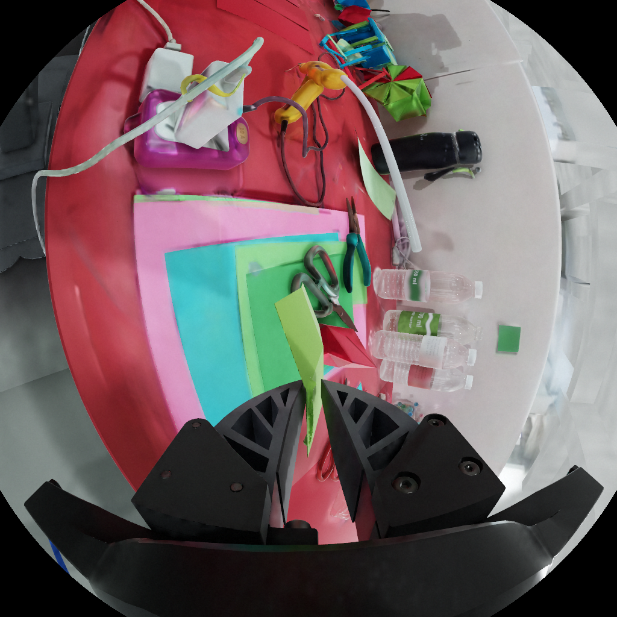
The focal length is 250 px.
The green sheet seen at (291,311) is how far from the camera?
Approximately 11.0 centimeters
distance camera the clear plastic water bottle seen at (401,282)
Approximately 45.4 centimeters
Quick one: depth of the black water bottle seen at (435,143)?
Approximately 35.9 centimeters
